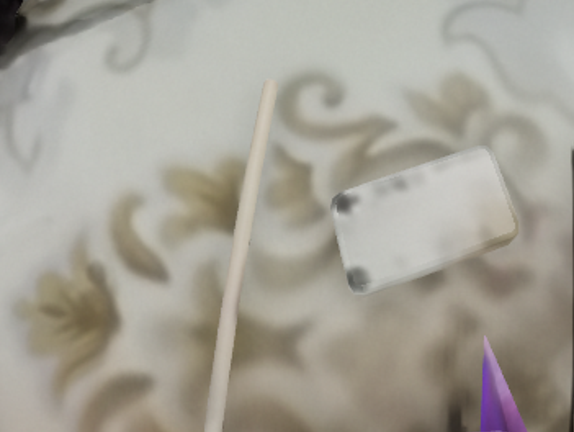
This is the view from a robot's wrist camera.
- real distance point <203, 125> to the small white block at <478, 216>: 76 mm
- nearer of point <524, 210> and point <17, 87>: point <524, 210>
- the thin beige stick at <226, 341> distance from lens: 138 mm
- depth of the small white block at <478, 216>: 134 mm
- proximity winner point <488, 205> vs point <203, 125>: point <488, 205>
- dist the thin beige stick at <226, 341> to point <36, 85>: 102 mm
